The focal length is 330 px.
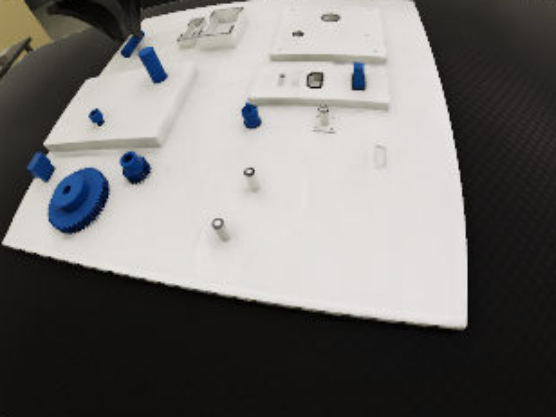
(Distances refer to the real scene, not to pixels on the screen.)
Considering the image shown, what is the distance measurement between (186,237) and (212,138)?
0.089m

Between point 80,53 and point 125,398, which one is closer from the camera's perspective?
point 125,398

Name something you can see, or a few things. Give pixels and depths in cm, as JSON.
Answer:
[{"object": "large blue gear", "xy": [69, 213], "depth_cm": 23.2}, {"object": "white task board", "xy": [381, 188], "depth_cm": 21.6}]

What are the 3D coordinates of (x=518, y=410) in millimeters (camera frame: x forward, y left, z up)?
(135, -147, -110)

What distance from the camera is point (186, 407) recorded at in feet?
0.538

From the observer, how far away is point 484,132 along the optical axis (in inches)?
9.36

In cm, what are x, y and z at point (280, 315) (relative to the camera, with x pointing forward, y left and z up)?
(18.8, -0.2, -6.2)

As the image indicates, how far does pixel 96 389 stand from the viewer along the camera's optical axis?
173mm

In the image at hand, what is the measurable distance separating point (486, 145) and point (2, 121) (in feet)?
2.027

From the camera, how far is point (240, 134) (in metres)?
0.258

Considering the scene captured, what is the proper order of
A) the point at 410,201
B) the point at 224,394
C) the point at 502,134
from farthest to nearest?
the point at 502,134 > the point at 410,201 > the point at 224,394

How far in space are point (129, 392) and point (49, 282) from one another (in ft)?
0.393

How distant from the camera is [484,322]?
0.548ft

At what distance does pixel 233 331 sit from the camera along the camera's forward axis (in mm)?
186

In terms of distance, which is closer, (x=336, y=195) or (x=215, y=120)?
(x=336, y=195)

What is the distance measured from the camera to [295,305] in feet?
0.601

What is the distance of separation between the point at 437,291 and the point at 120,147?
0.273 meters

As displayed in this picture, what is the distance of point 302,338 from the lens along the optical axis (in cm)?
17.9
